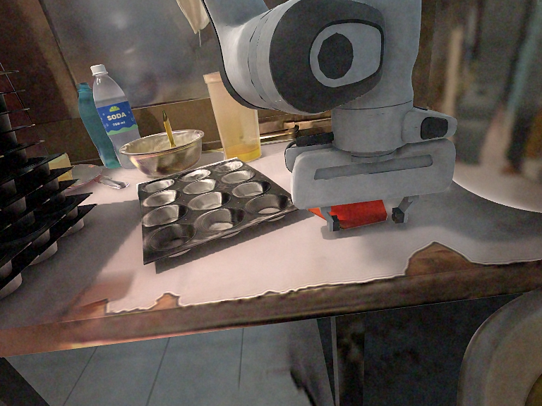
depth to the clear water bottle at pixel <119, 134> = 78 centimetres
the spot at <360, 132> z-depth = 29 centimetres
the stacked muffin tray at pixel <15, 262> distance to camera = 40 centimetres
